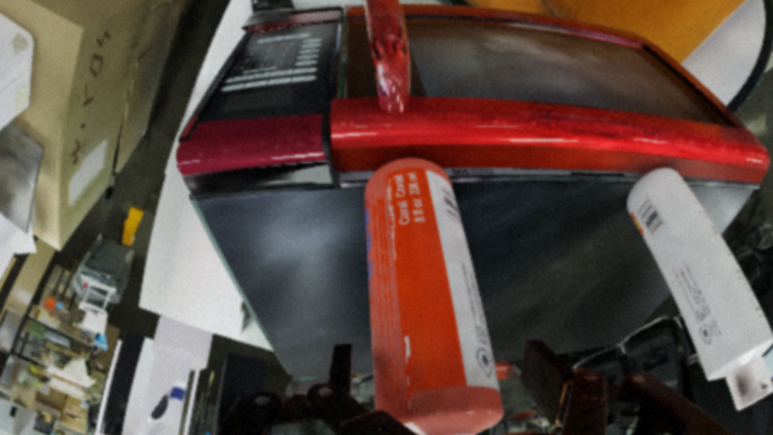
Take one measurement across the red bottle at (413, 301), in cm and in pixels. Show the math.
Real span ≈ 4.8 cm
Edge pixels: (370, 310), (478, 288)
Span in the image = √((478 - 370)² + (310 - 288)²) = 110 px
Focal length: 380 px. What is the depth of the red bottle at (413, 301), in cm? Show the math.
Distance from the camera = focal length × real span / span in the image = 380 × 4.8 / 110 = 16.6 cm
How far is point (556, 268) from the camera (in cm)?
30.0
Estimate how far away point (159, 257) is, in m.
0.730
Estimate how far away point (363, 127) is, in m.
0.200
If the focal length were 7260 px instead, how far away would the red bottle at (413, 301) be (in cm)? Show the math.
Distance from the camera = focal length × real span / span in the image = 7260 × 4.8 / 110 = 316.8 cm
